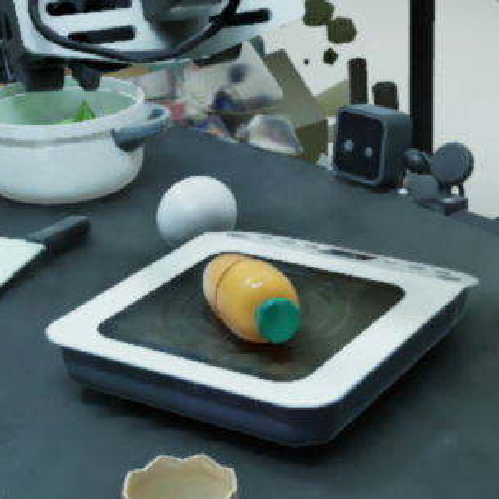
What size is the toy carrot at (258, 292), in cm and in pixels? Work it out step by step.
True size ≈ 3.7 cm
Edges: (258, 260), (258, 342)
Size in pixels = 342 − 260 = 82 px
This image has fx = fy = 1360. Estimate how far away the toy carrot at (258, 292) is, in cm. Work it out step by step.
Distance = focal length × true size ÷ size in pixels = 1360 × 3.7 ÷ 82 = 61.4 cm
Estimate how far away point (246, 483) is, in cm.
56.9
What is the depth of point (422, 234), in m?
0.809
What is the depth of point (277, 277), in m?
0.595
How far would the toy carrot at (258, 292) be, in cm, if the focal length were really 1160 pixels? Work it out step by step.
Distance = focal length × true size ÷ size in pixels = 1160 × 3.7 ÷ 82 = 52.3 cm
